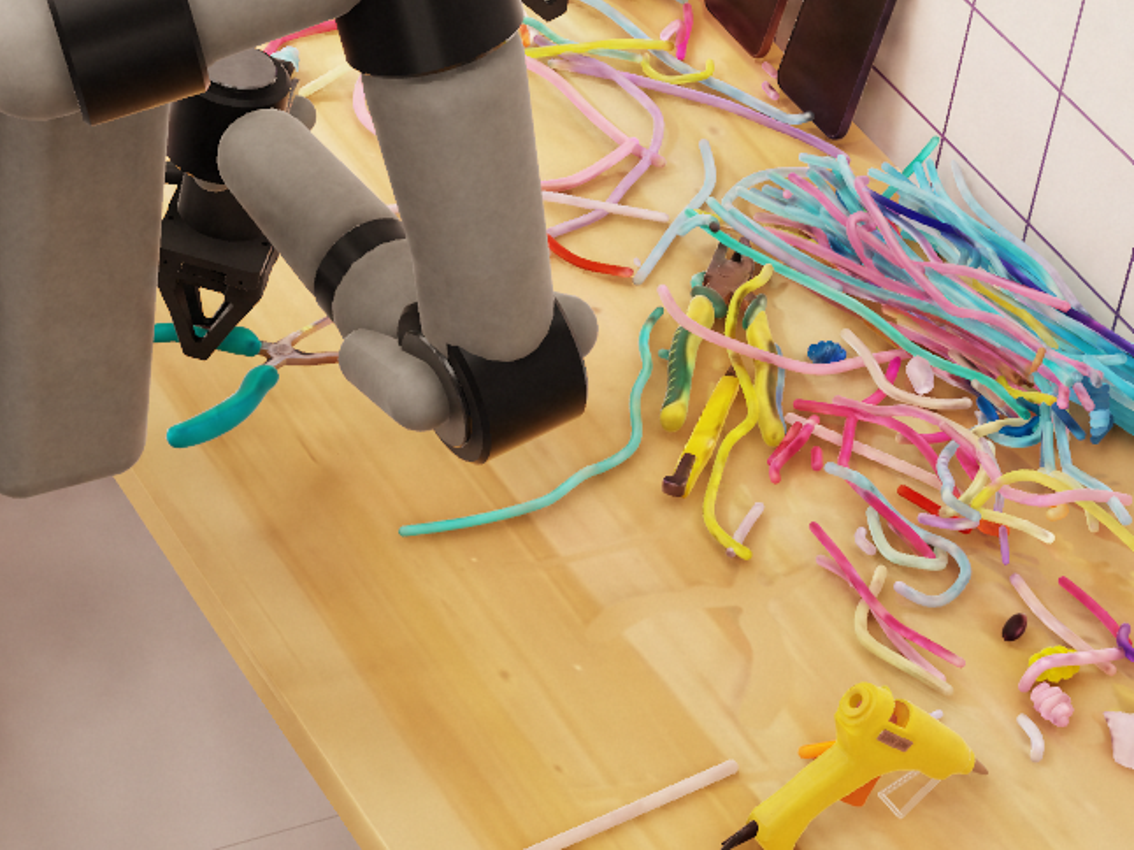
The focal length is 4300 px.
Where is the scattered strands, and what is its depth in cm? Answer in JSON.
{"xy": [1069, 475], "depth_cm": 254.1}
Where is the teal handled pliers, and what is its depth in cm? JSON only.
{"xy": [208, 422], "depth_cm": 248.5}
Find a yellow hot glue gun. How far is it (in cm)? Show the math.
Pixel: (866, 747)
Edge pixels: (746, 820), (939, 720)
Size in pixels = √((939 − 746)² + (820 − 720)²) = 217 px
Real size ≈ 11.8 cm
Depth = focal length × real size ÷ size in pixels = 4300 × 11.8 ÷ 217 = 233.8 cm
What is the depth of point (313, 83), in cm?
285.4
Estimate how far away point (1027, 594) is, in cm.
248.9
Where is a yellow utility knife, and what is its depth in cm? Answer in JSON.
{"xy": [718, 404], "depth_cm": 260.8}
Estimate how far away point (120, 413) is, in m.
2.261
